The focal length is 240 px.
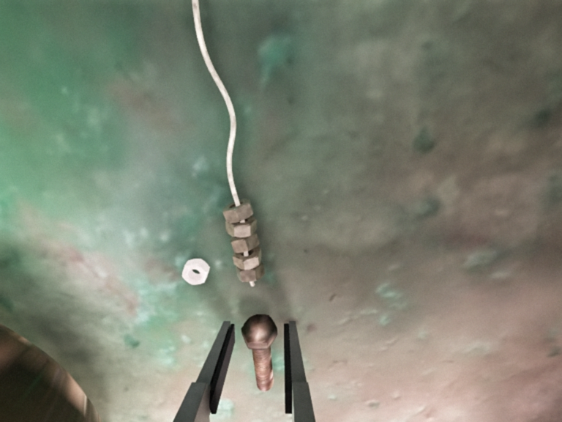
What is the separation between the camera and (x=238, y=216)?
111mm

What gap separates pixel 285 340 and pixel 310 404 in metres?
0.041

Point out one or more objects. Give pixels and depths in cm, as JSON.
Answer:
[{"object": "long bolt", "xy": [266, 331], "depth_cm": 13.9}, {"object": "white hex nut", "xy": [191, 278], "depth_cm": 13.4}]

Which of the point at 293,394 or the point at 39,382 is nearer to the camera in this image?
the point at 293,394

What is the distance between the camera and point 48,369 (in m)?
0.142

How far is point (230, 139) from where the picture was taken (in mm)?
105

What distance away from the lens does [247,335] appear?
0.448 feet

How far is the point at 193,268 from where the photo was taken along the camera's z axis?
0.131 metres

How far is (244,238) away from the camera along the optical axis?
4.60 inches

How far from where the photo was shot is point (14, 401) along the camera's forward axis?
11.4 cm

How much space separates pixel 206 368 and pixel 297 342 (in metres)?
0.047

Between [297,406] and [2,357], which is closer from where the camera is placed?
[297,406]

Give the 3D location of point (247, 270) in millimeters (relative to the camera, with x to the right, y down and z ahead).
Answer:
(-17, 31, 123)

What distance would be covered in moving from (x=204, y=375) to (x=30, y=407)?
0.093 m

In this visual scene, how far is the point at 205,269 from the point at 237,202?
0.152ft

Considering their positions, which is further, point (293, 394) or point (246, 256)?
point (246, 256)

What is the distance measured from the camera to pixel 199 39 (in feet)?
0.306

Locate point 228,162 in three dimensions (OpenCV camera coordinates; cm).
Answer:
(-2.4, -2.3, 11.0)
